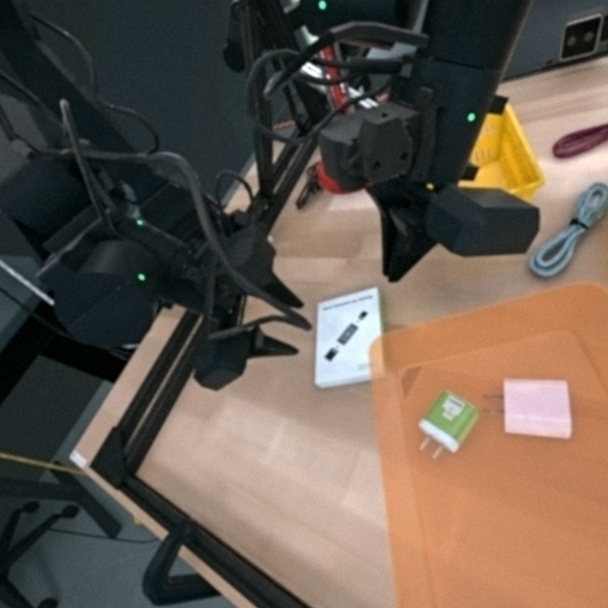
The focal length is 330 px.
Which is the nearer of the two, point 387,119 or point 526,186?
point 387,119

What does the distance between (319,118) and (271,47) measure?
0.138 meters

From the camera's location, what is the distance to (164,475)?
16.53 inches

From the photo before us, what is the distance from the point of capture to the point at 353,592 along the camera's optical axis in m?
0.247

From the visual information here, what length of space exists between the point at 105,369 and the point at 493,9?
3.487 feet

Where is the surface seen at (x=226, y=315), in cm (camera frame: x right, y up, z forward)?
(-7.6, -1.5, 33.1)

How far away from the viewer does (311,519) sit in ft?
0.976

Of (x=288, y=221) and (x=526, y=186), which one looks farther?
(x=288, y=221)

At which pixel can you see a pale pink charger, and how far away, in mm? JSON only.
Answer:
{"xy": [546, 399], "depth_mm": 234}

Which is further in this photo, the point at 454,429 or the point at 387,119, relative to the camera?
the point at 454,429

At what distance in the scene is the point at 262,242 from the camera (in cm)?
30.0

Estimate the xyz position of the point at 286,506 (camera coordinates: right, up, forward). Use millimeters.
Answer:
(-18, -210, 317)

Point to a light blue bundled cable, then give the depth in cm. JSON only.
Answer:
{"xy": [590, 196], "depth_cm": 33.0}

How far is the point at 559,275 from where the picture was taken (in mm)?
314

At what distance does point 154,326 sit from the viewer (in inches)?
24.99

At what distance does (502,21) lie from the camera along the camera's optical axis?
186 mm

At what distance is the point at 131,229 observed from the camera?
28.8 centimetres

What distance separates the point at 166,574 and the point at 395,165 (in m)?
0.410

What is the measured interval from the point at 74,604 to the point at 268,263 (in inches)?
74.65
